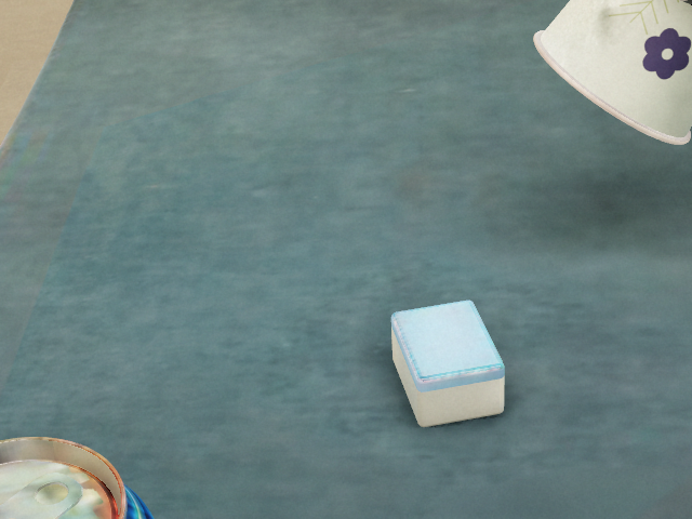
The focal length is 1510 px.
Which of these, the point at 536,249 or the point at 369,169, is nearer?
the point at 536,249

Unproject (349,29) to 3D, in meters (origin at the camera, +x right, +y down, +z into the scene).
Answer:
(0.002, -0.123, 0.808)

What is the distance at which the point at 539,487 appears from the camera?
0.509 metres

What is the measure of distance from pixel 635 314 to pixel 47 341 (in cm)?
22.9

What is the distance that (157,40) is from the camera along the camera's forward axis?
0.809 meters

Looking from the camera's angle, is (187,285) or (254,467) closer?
(254,467)

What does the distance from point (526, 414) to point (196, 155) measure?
0.237 meters

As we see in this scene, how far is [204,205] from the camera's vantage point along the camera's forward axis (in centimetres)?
66.8

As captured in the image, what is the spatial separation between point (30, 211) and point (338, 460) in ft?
0.722

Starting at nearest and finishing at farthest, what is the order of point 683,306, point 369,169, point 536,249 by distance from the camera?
point 683,306, point 536,249, point 369,169

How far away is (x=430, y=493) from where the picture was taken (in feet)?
1.671

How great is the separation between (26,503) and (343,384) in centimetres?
21.9

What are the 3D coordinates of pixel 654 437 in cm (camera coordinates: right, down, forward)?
(10.7, 6.2, 52.7)

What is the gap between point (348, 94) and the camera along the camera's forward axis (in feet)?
2.452

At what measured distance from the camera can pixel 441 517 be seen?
0.500 meters

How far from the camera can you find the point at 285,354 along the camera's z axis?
577mm

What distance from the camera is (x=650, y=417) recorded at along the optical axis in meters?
0.536
